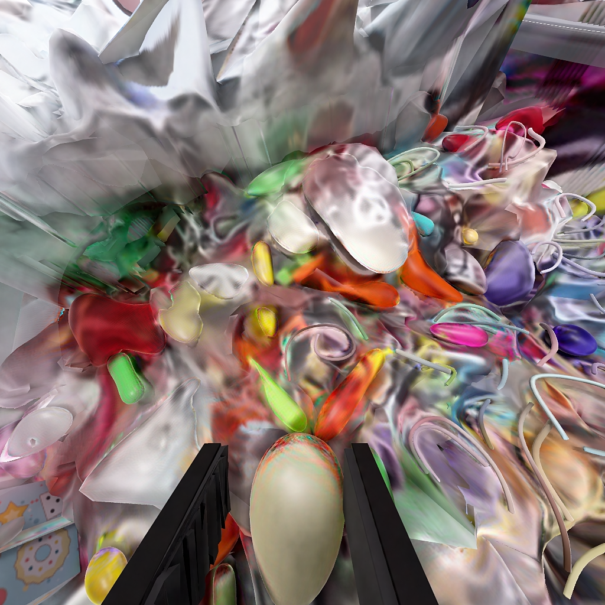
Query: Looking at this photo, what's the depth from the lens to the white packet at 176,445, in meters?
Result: 0.142 meters
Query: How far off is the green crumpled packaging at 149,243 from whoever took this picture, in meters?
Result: 0.208 meters
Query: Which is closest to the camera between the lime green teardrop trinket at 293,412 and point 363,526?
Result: Point 363,526
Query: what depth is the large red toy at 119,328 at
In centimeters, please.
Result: 19.3 centimeters
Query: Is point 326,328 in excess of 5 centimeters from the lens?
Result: Yes
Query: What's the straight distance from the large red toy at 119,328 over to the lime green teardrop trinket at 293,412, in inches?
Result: 7.4 inches
